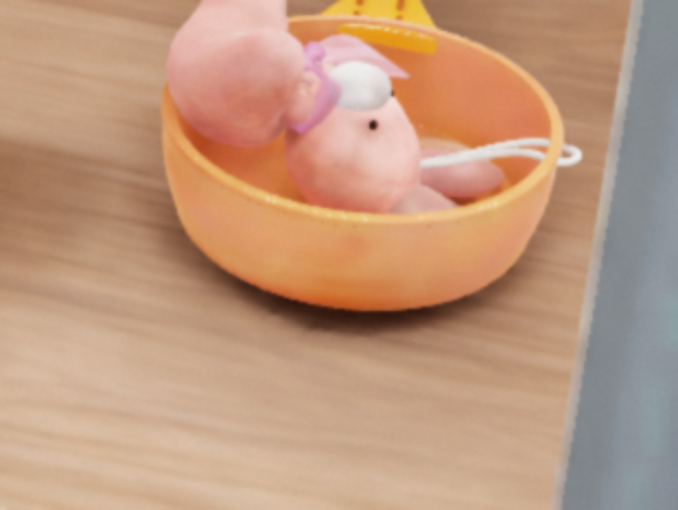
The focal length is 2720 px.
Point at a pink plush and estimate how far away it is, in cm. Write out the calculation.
Pixel: (381, 165)
Endpoints: (188, 21), (467, 196)
Size in the image = √((467 − 188)² + (196 − 21)²) = 329 px
Physical size ≈ 7.7 cm
Distance = focal length × physical size ÷ size in the image = 2720 × 7.7 ÷ 329 = 63.7 cm
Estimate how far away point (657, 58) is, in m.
0.069
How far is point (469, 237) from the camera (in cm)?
57.9
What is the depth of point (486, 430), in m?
0.573
